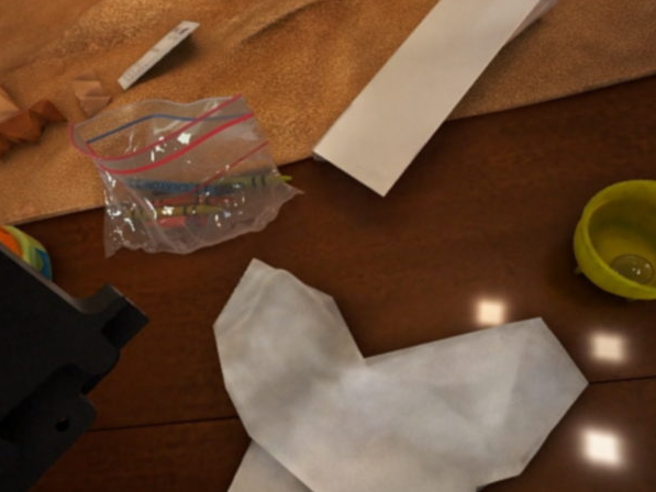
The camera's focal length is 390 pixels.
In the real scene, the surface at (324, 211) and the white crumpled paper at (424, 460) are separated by 0.156 m, point to point.
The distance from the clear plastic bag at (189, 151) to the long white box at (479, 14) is 0.196 m.
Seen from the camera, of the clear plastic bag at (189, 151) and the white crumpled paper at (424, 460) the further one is the clear plastic bag.
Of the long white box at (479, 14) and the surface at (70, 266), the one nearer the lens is the long white box at (479, 14).
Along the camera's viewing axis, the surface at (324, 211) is 0.263 m out.
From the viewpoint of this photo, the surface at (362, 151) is 0.230 m away.
